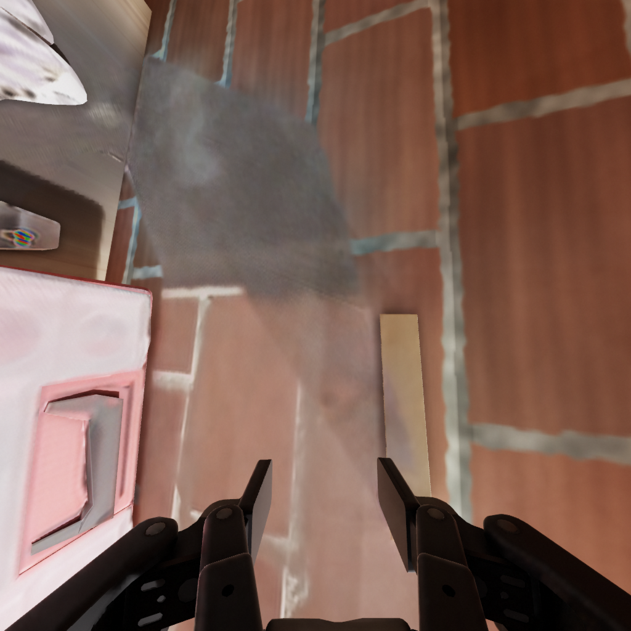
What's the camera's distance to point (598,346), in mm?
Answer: 180 mm.
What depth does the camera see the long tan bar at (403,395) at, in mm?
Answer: 199 mm.
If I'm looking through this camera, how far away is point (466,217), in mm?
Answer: 224 mm.
